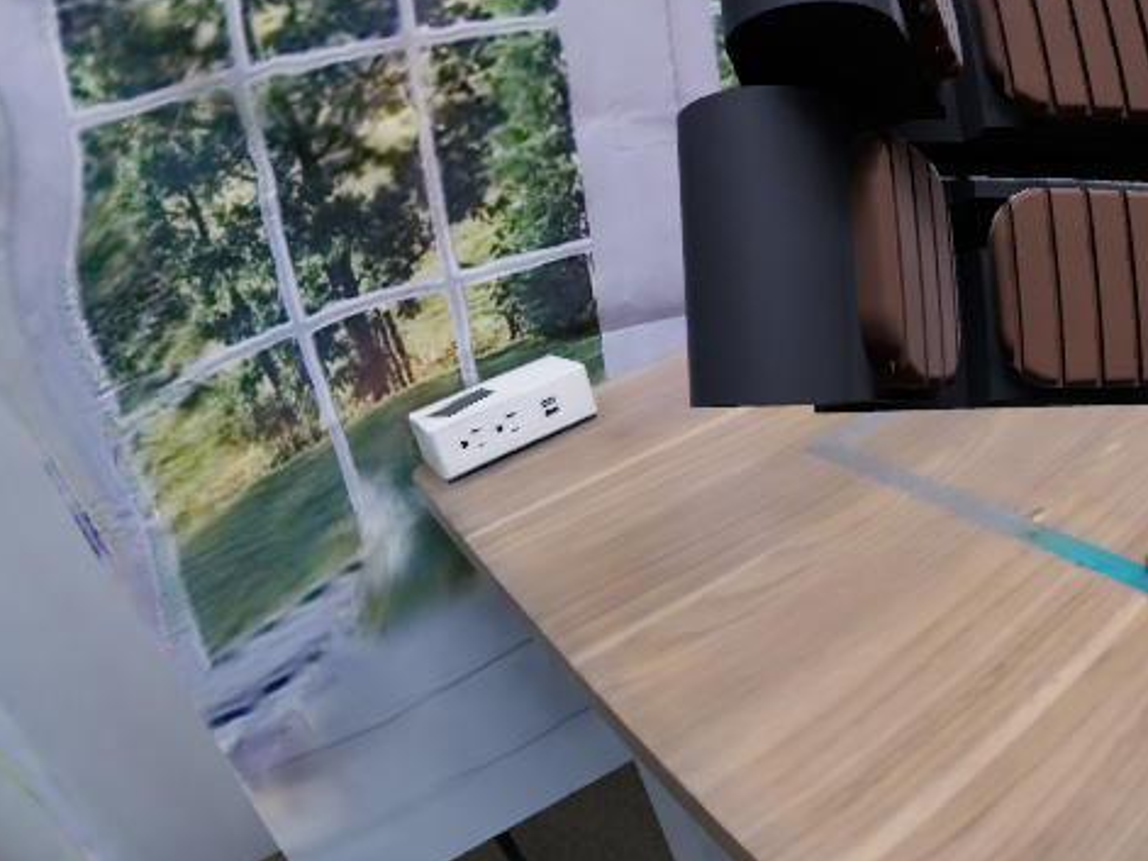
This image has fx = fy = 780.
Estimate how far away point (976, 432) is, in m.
0.477
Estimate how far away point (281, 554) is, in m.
0.576
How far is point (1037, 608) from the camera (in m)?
0.321
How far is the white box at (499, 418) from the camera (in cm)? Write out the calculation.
Physical size: about 14.7 cm
Endpoints: (422, 452), (588, 380)
Apparent size = sqrt((588 - 422)^2 + (452 - 380)^2) = 181 px
Depth = focal length * physical size / apparent size = 780 * 14.7 / 181 = 63.3 cm
